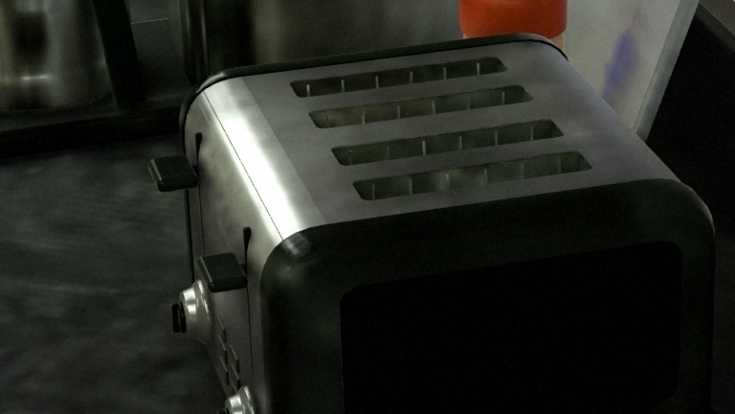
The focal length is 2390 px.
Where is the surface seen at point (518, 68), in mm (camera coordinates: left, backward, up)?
(-93, -1468, 85)

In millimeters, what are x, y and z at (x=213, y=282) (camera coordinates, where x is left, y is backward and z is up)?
(83, -1296, -41)

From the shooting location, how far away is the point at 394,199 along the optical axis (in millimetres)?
1299

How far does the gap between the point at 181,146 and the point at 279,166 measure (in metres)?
0.16

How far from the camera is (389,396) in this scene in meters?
1.29

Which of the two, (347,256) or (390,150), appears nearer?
(347,256)

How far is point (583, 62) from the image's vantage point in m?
1.77

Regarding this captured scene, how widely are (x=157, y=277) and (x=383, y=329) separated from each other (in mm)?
396

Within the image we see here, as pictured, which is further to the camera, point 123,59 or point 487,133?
point 123,59

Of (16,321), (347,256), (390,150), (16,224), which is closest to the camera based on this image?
(347,256)

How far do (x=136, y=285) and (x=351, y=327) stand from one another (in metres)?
0.39

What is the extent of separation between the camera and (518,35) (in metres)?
1.52

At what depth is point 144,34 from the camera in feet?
6.58

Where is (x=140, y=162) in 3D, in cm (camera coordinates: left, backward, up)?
(17.3, -182.1, 3.4)

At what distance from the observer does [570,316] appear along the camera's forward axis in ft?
4.27

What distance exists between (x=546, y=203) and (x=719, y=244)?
401 mm

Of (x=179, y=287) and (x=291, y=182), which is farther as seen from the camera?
(x=179, y=287)

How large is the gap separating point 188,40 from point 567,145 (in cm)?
58.8

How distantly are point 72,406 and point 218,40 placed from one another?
450 millimetres

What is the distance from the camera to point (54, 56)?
6.016 feet

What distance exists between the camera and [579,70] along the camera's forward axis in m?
1.77

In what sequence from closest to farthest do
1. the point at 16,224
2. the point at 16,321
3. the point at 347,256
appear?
the point at 347,256
the point at 16,321
the point at 16,224

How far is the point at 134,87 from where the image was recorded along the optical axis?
1838 mm
